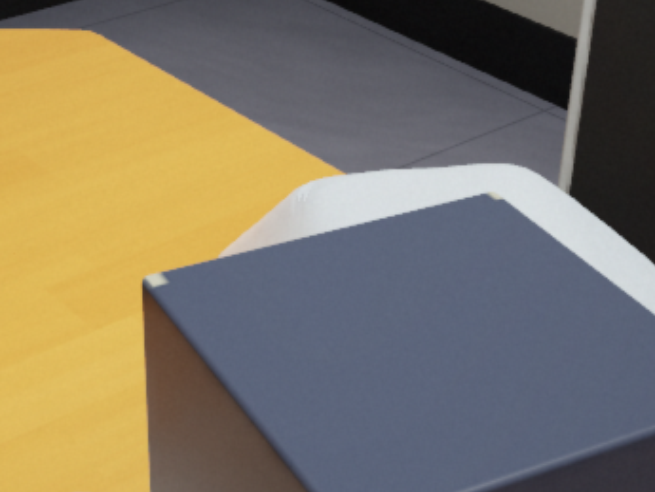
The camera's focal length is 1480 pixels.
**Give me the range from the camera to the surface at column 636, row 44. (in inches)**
About 41.3 inches.

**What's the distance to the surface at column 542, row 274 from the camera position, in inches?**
About 11.3 inches.

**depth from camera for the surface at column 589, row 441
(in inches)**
About 9.6 inches.

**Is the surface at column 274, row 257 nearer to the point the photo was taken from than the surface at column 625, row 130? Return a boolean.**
True

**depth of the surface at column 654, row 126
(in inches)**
About 41.7 inches.

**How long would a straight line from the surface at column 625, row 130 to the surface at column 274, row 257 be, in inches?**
About 32.6 inches.

